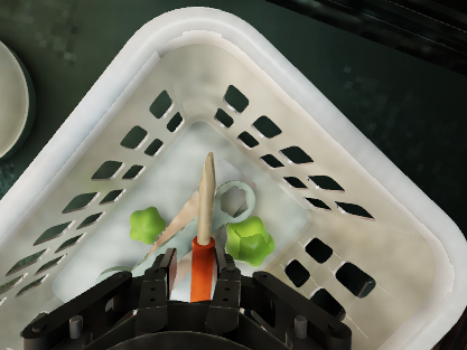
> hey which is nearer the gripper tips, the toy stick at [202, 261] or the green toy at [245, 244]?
I'd say the toy stick.
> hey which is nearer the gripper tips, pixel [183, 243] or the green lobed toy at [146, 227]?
I'd say pixel [183, 243].
